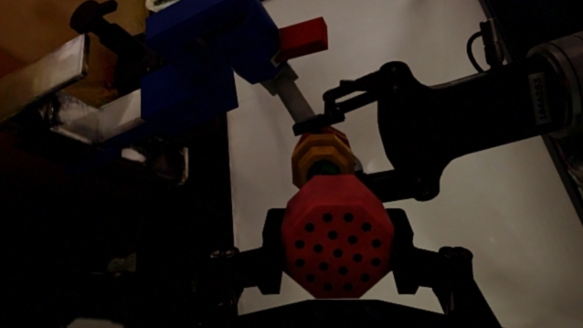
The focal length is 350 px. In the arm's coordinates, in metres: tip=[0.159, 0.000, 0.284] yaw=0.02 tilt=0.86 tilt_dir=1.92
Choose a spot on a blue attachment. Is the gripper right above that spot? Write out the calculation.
Blue attachment: pixel (192, 73)
Going straight down, the gripper lands at: (411, 270)
Offset right in the picture ≈ -0.119 m
Offset up in the picture ≈ 0.128 m
Picture right, in the arm's axes = (cos(yaw), sin(yaw)) = (cos(0.02), sin(0.02)) = (1.000, 0.020)
Picture up, in the arm's axes = (-sin(yaw), cos(yaw)) = (-0.020, 1.000)
Move = offset right × picture right + offset up × picture up = -0.119 × (1.000, 0.020) + 0.128 × (-0.020, 1.000) = (-0.122, 0.126) m
Goal = tip + move = (0.159, 0.000) + (-0.122, 0.126) = (0.037, 0.126) m
Length of the move = √((-0.122)² + 0.126²) = 0.175 m
Lined up (within 0.02 m)? 0.175 ≥ 0.02, so no
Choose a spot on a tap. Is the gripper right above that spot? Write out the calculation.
Tap: pixel (25, 89)
Going straight down, the gripper lands at: (411, 270)
Offset right in the picture ≈ -0.229 m
Offset up in the picture ≈ 0.113 m
Picture right, in the arm's axes = (cos(yaw), sin(yaw)) = (cos(0.02), sin(0.02)) = (1.000, 0.020)
Picture up, in the arm's axes = (-sin(yaw), cos(yaw)) = (-0.020, 1.000)
Move = offset right × picture right + offset up × picture up = -0.229 × (1.000, 0.020) + 0.113 × (-0.020, 1.000) = (-0.231, 0.108) m
Goal = tip + move = (0.159, 0.000) + (-0.231, 0.108) = (-0.072, 0.108) m
Length of the move = √((-0.231)² + 0.108²) = 0.255 m
Lined up (within 0.02 m)? 0.255 ≥ 0.02, so no
